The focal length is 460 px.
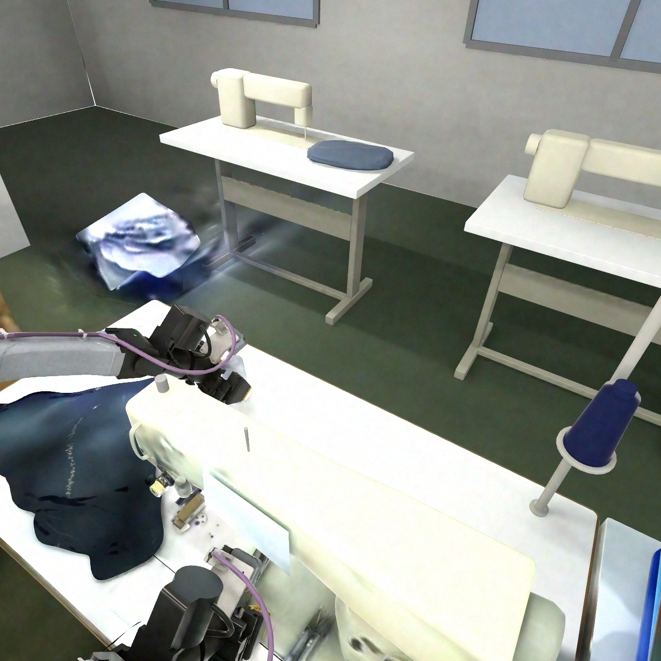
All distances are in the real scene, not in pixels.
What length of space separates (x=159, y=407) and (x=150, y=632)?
261 mm

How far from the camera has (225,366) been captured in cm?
93.1

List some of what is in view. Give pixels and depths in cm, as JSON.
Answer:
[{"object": "grey metal thread snips", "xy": [309, 630], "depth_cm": 65.5}, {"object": "navy cone", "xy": [604, 415], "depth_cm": 56.1}]

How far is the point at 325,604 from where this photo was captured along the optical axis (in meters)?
0.69

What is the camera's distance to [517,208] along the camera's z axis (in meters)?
1.79

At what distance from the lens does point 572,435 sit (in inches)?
24.20

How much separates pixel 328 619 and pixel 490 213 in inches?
59.60

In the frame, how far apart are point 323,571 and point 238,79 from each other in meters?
2.33

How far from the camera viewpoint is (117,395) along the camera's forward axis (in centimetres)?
97.9

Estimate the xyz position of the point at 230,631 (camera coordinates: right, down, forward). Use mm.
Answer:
(-110, 333, 514)

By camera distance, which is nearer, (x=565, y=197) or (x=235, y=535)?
(x=235, y=535)

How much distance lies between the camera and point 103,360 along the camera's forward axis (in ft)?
2.29

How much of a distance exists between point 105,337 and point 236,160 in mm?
1632

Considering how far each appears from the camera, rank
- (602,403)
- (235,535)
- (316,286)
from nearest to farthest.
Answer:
(602,403)
(235,535)
(316,286)

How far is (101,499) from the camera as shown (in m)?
0.80

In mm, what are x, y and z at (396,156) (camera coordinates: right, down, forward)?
(317, -830, 2190)

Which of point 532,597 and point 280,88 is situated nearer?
point 532,597

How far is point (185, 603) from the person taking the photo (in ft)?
1.58
